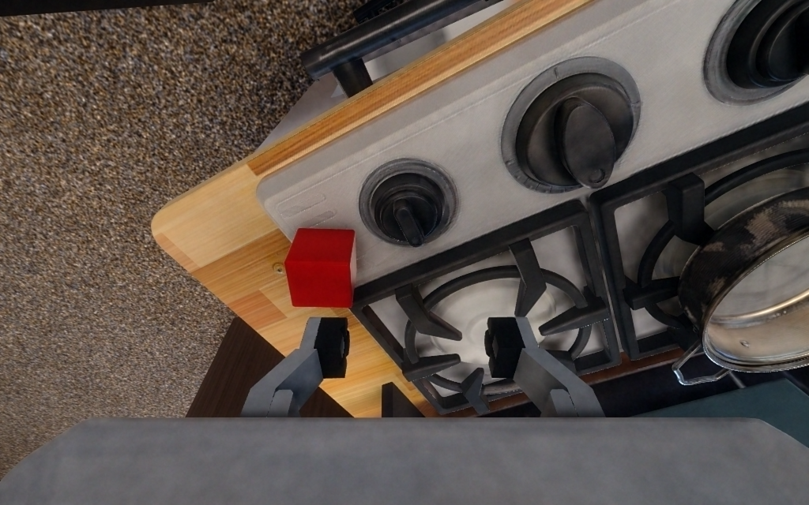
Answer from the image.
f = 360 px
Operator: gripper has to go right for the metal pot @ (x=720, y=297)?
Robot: yes
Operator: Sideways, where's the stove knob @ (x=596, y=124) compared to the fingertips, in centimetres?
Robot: 7 to the right
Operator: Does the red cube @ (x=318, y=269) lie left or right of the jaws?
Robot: left
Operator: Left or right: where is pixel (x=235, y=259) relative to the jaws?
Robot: left
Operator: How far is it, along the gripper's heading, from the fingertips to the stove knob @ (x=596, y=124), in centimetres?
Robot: 4
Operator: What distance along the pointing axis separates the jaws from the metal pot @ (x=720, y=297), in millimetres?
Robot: 10
